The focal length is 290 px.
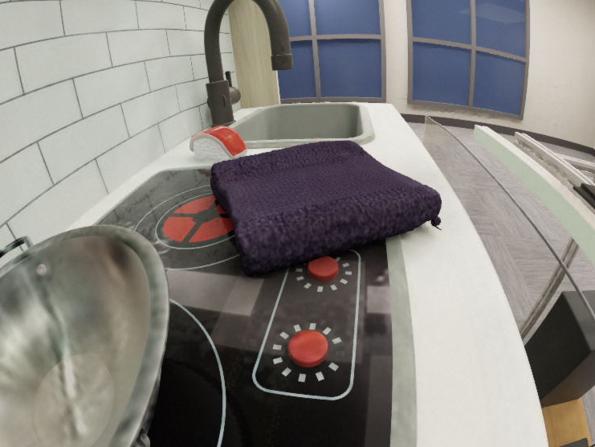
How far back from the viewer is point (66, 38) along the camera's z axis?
13.9cm

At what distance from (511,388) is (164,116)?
36.3 centimetres

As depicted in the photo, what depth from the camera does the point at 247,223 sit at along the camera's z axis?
10.7 cm

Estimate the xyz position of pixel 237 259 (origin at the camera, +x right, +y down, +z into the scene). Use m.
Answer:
(-0.026, 0.015, 0.121)

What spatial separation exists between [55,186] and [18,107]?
0.069m

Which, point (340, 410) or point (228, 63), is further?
point (228, 63)

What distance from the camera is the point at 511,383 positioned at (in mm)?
62

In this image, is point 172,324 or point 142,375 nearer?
point 142,375

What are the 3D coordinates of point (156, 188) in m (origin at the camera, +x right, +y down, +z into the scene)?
(-0.108, -0.028, 0.200)

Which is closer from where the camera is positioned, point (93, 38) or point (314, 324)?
point (314, 324)

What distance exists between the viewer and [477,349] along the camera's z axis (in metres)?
0.076

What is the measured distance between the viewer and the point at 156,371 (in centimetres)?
3.6

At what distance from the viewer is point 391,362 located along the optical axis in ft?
0.243

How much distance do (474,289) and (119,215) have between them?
210mm

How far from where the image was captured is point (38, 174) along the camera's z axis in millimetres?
142

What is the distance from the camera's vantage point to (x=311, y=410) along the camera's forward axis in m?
0.064

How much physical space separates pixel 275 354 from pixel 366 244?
2.40 inches
